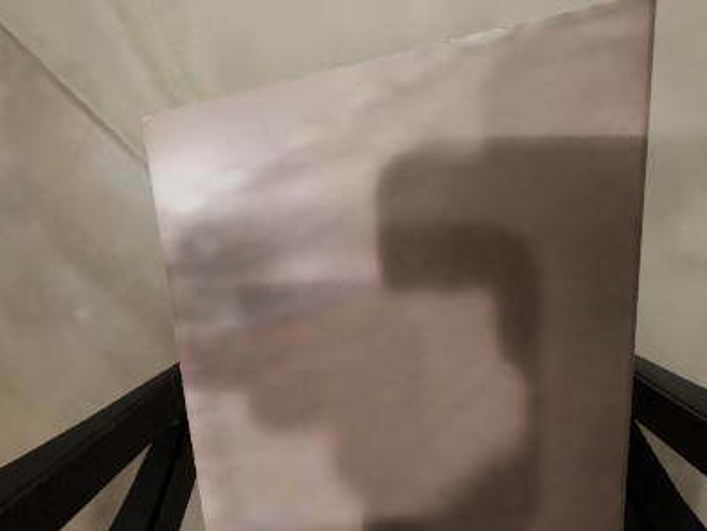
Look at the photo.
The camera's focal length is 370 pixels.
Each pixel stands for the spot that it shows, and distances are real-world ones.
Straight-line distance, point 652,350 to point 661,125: 0.07 meters.
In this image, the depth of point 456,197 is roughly 0.04 meters.
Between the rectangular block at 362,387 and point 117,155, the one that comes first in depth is the rectangular block at 362,387.
